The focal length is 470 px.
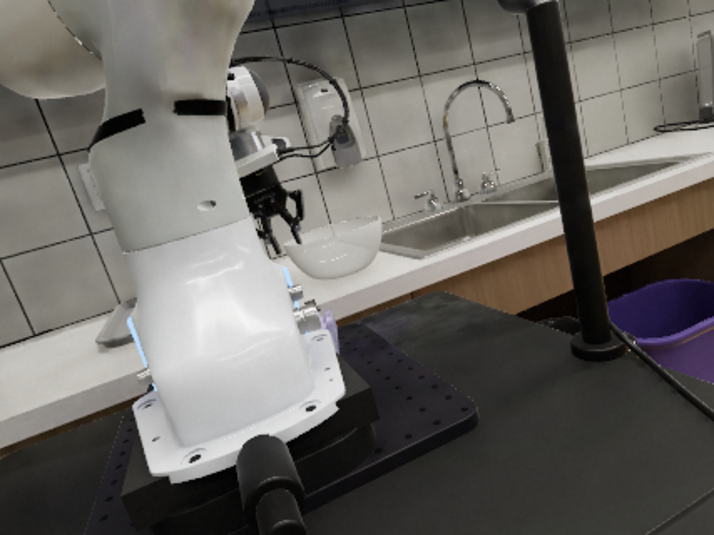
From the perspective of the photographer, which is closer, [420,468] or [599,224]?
[420,468]

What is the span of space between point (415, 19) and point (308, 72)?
1.258 ft

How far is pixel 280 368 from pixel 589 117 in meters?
1.737

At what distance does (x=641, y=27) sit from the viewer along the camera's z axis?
5.626 feet

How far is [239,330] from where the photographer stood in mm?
336

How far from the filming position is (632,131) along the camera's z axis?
1759 millimetres

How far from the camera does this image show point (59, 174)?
3.877 ft

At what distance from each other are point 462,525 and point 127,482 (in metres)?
0.212

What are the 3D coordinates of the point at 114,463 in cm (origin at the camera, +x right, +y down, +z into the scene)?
(-22.5, 18.3, 44.9)

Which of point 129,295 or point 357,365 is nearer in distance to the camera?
point 357,365

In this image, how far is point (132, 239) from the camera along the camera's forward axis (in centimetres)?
37.5

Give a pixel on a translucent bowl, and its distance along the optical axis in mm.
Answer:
[346,254], 858 mm

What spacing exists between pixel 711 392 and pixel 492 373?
0.553ft

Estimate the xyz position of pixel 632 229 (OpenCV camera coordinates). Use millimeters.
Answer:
(620, -84, 1034)

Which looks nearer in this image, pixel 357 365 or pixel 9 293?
pixel 357 365

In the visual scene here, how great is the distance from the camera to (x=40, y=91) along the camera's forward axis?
40.7cm

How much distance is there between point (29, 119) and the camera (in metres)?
1.149

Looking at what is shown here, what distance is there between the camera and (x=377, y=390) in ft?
1.456
